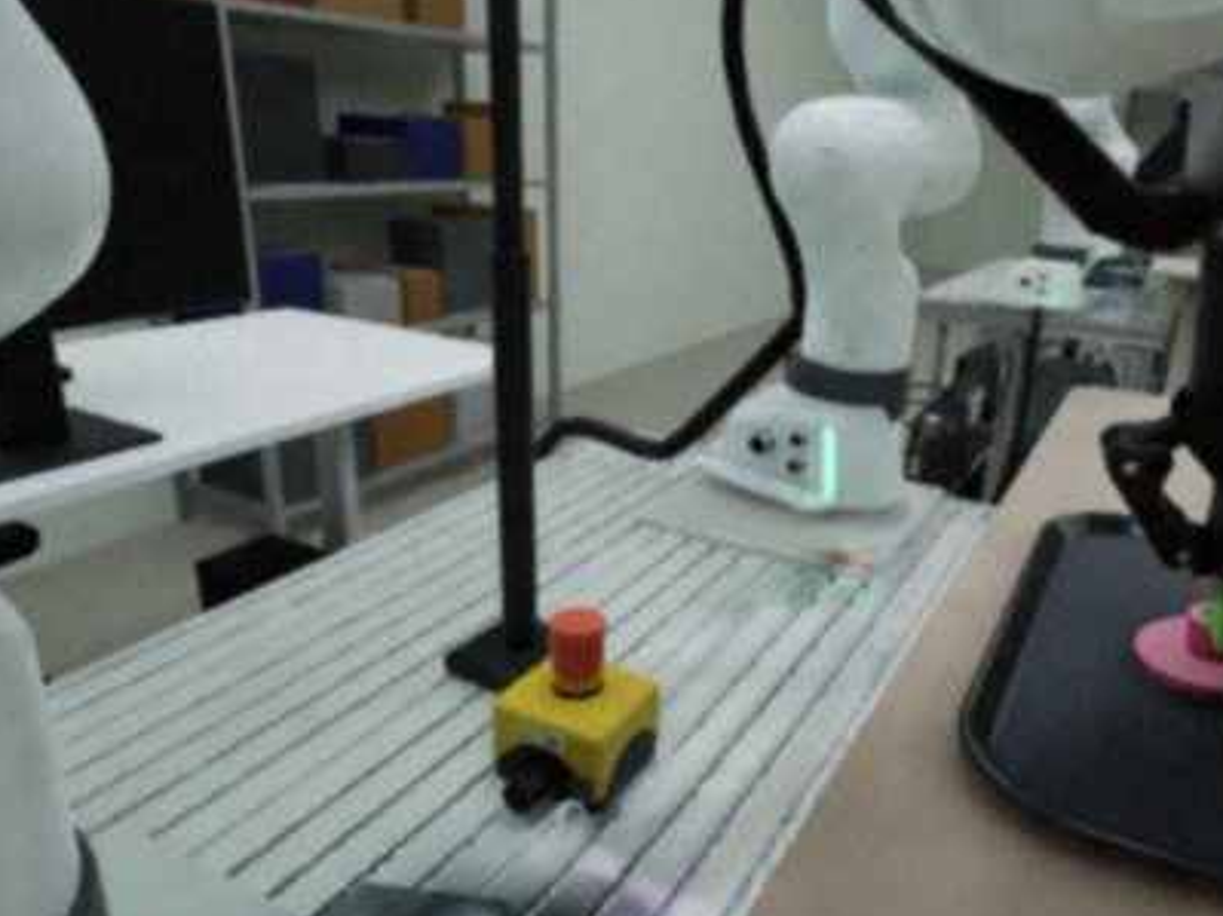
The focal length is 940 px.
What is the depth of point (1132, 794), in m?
0.379
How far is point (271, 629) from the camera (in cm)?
72.0
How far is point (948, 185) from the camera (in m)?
0.902
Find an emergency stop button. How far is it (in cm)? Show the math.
Position in the image: (605, 742)
Opposite edges: (491, 710), (658, 710)
Size in pixels = 658 - 491 = 167 px
True size: about 9.9 cm
Depth = focal length * true size / size in pixels = 940 * 9.9 / 167 = 55.7 cm
